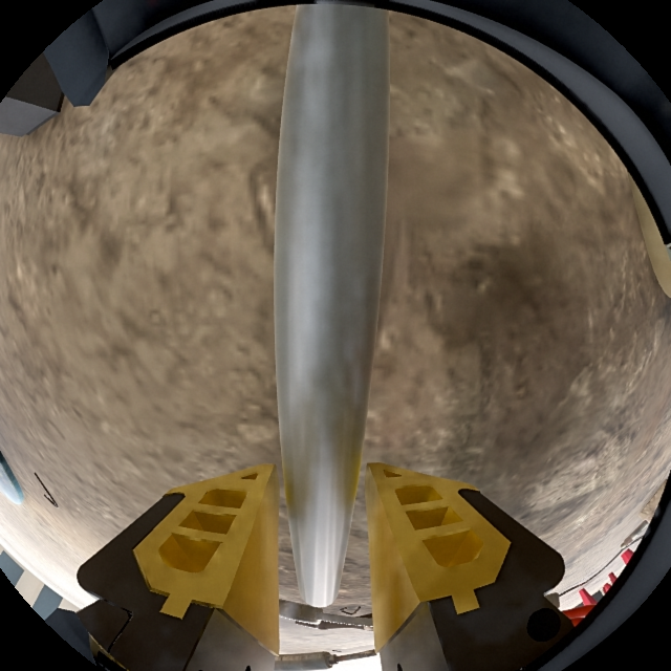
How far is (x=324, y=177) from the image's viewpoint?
1.76 inches

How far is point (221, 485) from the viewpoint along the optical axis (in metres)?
0.06

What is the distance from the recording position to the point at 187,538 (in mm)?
39

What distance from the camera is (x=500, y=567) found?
0.094ft

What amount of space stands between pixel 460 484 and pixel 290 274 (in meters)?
0.07

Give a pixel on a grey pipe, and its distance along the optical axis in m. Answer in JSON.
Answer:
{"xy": [324, 131], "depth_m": 0.042}

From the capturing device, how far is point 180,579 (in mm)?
27

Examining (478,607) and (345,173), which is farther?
(345,173)

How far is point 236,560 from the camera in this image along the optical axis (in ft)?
0.12

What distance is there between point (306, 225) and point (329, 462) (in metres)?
0.05

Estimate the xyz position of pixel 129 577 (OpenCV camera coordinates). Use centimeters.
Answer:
(-3.2, 3.8, 2.4)

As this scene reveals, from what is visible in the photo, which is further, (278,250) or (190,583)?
(278,250)

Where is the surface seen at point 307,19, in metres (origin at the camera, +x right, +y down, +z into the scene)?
(-0.006, -0.070, 0.033)

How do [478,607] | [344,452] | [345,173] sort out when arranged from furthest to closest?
1. [344,452]
2. [345,173]
3. [478,607]

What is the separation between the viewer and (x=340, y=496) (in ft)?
0.23

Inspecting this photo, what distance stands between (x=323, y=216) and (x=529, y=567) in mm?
70

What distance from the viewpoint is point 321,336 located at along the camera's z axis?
5.4 centimetres
